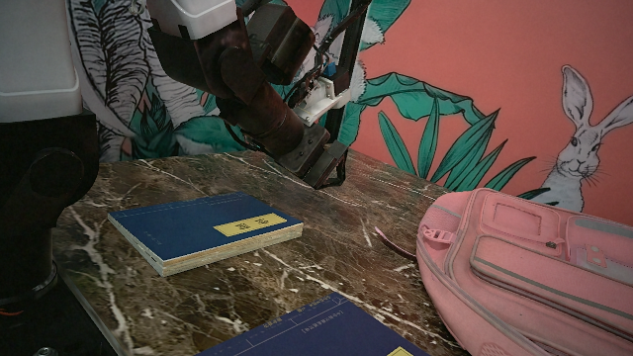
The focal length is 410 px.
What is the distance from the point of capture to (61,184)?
27.5 cm

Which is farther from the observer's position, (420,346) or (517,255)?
(517,255)

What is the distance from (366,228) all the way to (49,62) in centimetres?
43.1

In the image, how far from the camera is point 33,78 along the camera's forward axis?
0.250 m

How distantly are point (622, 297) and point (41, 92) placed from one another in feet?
1.902

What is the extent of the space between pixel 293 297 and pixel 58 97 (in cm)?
26.1

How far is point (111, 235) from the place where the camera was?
432 millimetres

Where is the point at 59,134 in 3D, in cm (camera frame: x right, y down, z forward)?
(-17.0, -2.8, 26.8)

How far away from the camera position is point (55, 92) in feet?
0.852

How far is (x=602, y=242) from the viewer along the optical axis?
0.570 metres

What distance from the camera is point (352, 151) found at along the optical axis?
0.979m

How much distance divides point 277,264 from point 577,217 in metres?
0.477

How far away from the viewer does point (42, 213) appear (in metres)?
0.272

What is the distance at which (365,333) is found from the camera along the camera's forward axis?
0.354m

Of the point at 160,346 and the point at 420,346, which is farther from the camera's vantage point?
the point at 420,346

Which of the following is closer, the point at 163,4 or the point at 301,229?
the point at 163,4

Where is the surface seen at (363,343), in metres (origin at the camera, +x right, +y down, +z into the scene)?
(0.039, 0.139, 0.341)

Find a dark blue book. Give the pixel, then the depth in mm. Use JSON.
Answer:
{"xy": [218, 217], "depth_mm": 494}
